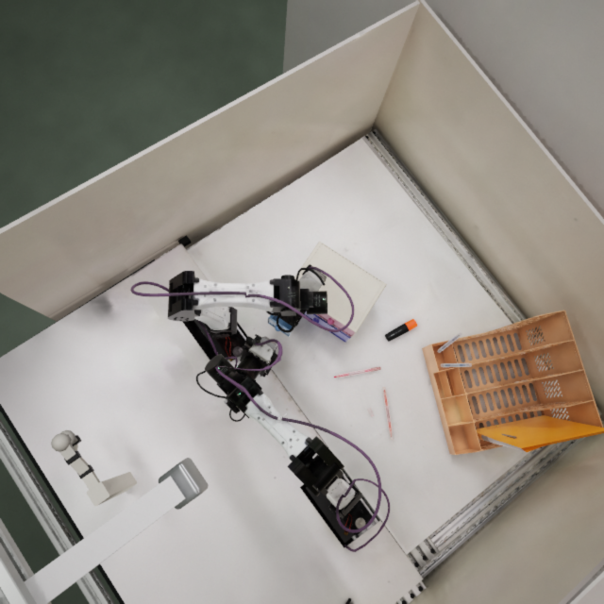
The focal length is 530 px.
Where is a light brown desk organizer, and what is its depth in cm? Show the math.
Position in the image: (575, 399)
Opposite edges: (437, 406), (584, 367)
Span in the image = √((584 - 437)² + (406 - 367)²) = 152 px
Real span ≈ 40.8 cm
Depth = focal length · real span / span in the image = 530 · 40.8 / 152 = 142.3 cm
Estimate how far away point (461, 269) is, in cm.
171.7
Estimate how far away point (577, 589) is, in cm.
107.9
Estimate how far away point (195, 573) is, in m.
1.455
